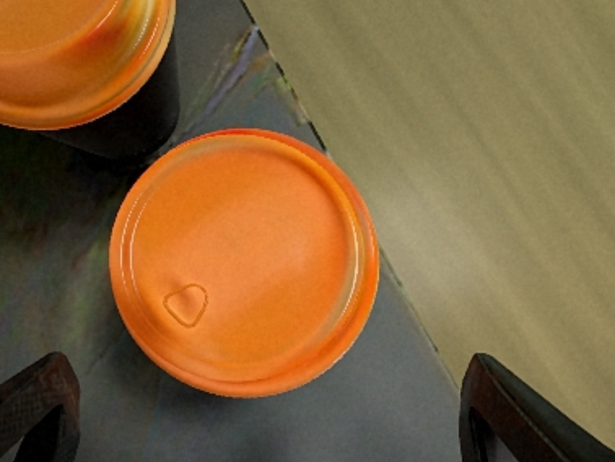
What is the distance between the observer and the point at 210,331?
0.123 metres

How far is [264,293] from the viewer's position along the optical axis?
128mm

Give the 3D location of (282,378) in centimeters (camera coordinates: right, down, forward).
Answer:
(-0.9, 4.9, 13.6)

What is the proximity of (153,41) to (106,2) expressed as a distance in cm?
1.7

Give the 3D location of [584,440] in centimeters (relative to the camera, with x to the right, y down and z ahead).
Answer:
(4.6, 3.6, 7.0)

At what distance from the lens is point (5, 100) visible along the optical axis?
5.99 inches

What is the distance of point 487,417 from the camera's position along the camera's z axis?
0.088m

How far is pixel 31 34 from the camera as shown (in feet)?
0.466

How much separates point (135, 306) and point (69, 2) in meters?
0.094

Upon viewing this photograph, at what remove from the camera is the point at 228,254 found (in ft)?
0.427

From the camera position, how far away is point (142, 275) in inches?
4.96

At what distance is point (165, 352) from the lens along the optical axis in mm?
119

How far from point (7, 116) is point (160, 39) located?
0.056 m

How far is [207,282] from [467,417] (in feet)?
0.254

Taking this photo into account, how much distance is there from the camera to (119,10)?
0.148 meters

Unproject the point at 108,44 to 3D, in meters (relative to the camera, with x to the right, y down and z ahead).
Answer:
(-0.062, -0.054, 0.149)

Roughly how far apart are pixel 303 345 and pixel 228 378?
0.023 metres
